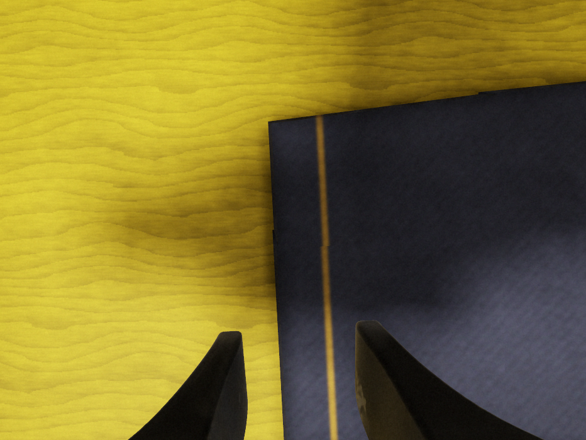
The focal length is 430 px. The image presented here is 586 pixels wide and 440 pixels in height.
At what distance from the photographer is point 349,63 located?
14.5 cm

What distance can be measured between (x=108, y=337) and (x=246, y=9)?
0.397ft

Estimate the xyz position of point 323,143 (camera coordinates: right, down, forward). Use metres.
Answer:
(0.010, -0.025, 0.141)

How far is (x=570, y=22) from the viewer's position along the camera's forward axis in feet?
0.472

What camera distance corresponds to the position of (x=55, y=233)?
0.148 metres

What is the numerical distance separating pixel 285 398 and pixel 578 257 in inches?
4.17

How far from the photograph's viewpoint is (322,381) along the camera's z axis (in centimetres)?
14.3

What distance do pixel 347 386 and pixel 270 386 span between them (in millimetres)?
26

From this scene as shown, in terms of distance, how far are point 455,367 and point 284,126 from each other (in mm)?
97

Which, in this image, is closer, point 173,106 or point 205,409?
point 205,409

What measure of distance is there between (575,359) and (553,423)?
0.022 metres

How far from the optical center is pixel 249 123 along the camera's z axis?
0.146 m

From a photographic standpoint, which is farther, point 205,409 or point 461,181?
point 461,181

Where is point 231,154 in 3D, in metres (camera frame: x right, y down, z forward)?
(-0.021, -0.022, 0.147)

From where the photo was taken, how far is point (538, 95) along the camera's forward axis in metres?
0.140

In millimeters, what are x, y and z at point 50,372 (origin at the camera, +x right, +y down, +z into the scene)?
(-84, 53, 149)

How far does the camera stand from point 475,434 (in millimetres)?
64

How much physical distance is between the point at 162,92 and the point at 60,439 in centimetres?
12.5

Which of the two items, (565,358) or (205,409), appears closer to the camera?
(205,409)

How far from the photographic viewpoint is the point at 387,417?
88 mm

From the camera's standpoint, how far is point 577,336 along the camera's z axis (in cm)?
14.1
